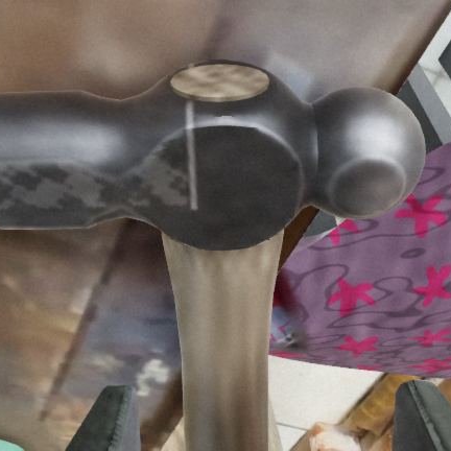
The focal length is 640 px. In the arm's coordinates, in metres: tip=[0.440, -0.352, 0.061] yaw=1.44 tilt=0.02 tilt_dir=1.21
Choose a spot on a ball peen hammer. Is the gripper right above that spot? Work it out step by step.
Ball peen hammer: pixel (231, 158)
Spot straight below the gripper: (259, 328)
Offset right in the image ~ -0.005 m
Offset up in the image ~ 0.042 m
Image right, in the arm's axes = (cos(yaw), sin(yaw)) = (cos(1.44), sin(1.44)) = (0.130, 0.991)
Image up, in the arm's axes = (-sin(yaw), cos(yaw)) = (-0.991, 0.130)
Move = offset right * image right + offset up * image up = -0.005 * (0.130, 0.991) + 0.042 * (-0.991, 0.130) = (-0.042, 0.001) m
Target = tip + move = (0.440, -0.352) + (-0.042, 0.001) = (0.398, -0.351) m
Distance to move = sqrt((-0.042)**2 + 0.001**2) = 0.042 m
Lined up (within 0.02 m)? 0.042 >= 0.02, so no
